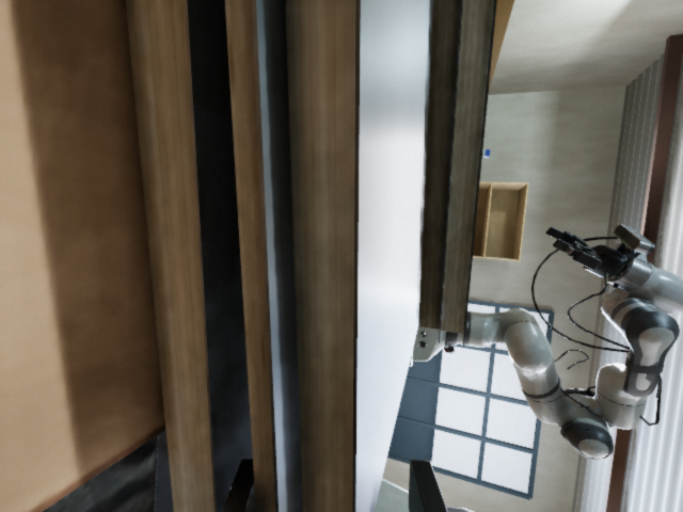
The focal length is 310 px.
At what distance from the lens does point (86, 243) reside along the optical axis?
0.259 feet

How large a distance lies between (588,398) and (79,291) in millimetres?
1298

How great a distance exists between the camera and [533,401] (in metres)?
0.957

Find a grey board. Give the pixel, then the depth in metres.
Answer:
(477, 27), 0.186 metres

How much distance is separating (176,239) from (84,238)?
0.021 meters

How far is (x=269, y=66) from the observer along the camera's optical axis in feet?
0.204

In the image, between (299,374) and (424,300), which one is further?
(424,300)

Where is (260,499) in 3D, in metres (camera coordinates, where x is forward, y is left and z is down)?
(0.100, 0.026, 0.079)

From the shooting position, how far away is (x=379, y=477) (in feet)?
0.376

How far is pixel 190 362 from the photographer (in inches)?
3.86

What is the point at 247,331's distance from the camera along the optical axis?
8.9 centimetres

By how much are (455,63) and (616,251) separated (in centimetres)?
85.2

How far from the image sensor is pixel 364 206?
69 millimetres

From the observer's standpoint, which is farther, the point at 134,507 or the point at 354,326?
the point at 134,507

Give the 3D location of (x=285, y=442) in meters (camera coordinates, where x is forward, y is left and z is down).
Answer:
(0.080, 0.015, 0.048)

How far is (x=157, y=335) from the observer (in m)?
0.101

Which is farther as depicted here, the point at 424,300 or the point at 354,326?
the point at 424,300

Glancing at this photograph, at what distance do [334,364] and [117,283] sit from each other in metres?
0.066
